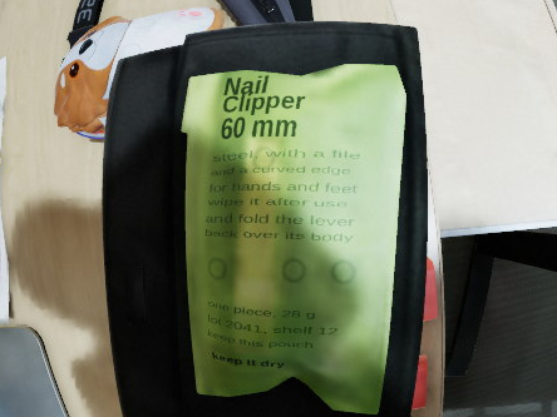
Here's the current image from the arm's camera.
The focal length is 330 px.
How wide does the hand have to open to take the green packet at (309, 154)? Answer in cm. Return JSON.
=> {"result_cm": 5.7}
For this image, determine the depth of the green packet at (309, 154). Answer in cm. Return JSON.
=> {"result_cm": 7.7}
